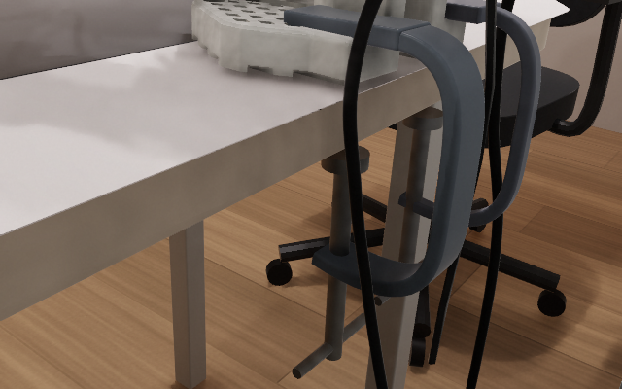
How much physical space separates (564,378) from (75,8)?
1.143 m

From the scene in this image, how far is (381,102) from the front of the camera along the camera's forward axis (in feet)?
0.811

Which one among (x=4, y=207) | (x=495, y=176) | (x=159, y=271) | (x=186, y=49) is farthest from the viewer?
(x=159, y=271)

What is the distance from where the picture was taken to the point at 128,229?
0.157 m

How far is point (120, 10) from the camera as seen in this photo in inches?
12.38

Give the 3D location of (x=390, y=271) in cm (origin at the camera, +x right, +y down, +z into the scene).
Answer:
(3.0, 2.9, 24.1)

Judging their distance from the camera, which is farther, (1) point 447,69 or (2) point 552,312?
(2) point 552,312

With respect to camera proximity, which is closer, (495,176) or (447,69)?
(447,69)

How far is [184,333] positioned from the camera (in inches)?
41.79

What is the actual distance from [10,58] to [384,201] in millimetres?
1628

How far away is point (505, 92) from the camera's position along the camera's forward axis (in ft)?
3.814

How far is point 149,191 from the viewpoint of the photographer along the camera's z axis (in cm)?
15.9

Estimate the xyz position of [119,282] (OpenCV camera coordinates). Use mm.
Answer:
(-417, 191, 1388)

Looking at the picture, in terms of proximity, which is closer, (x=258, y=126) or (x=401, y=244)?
(x=258, y=126)

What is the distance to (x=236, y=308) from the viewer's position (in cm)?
132.8

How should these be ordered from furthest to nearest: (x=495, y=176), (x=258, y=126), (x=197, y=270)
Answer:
(x=197, y=270)
(x=495, y=176)
(x=258, y=126)

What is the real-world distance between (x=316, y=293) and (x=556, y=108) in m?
0.618

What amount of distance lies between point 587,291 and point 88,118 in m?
1.482

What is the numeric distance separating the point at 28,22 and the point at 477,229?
150.5 cm

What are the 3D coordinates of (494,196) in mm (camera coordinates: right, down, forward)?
(87, 1, 305)

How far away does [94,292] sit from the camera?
4.432 feet

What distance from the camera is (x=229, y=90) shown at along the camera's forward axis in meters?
0.207

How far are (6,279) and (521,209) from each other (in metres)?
1.819
